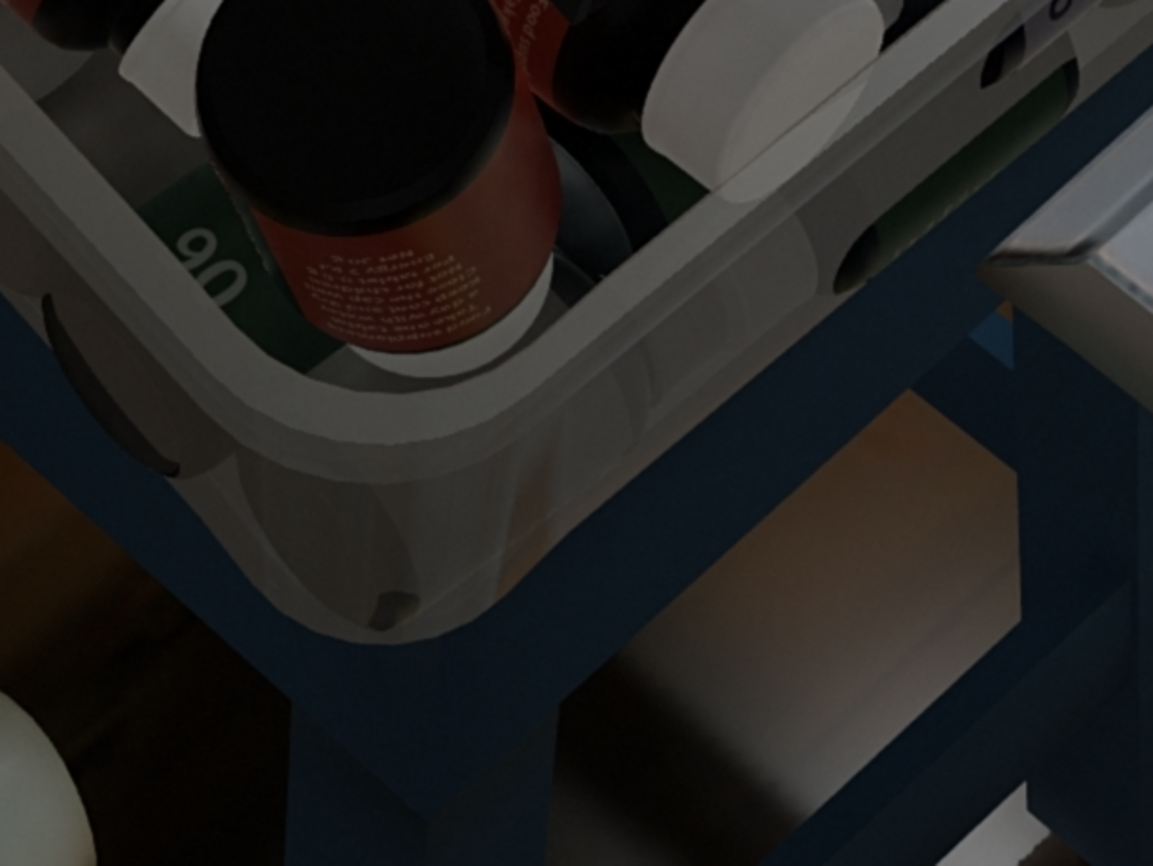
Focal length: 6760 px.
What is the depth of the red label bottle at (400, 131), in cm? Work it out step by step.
Actual size ≈ 5.9 cm
Opposite edges: (238, 213), (524, 70)
Size in the image = √((524 - 238)² + (213 - 70)²) = 320 px
Depth = focal length · actual size / size in the image = 6760 · 5.9 / 320 = 124.6 cm
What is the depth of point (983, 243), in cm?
146.1
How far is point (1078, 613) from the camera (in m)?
1.655
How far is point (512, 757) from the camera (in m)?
1.424
